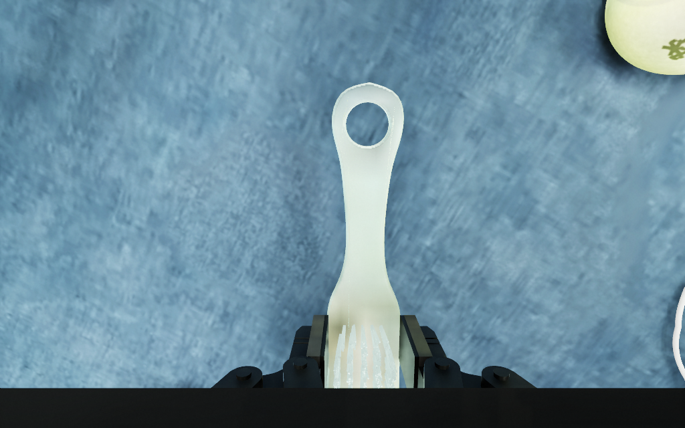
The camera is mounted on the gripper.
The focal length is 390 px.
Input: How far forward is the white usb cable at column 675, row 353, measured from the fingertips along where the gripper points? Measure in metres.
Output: The white usb cable at column 675, row 353 is 0.051 m ahead.
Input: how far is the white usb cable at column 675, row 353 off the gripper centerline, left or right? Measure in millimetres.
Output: Estimate: 188 mm to the right.
